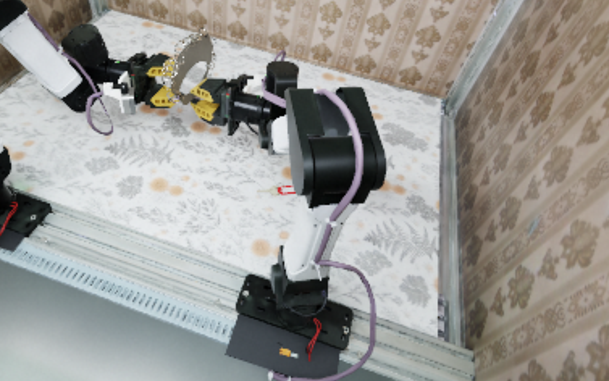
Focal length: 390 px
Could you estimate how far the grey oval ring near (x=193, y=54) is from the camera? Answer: 67.6 cm
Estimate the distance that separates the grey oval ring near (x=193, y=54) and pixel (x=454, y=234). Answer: 69.7 cm
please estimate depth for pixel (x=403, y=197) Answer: 91.4 cm
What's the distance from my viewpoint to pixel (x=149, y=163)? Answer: 85.0 cm
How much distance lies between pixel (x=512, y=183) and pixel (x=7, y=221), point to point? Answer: 93.6 cm
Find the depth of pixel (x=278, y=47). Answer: 119.8 cm
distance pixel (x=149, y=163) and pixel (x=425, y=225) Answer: 62.4 cm
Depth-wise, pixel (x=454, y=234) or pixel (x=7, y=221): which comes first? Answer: pixel (x=7, y=221)
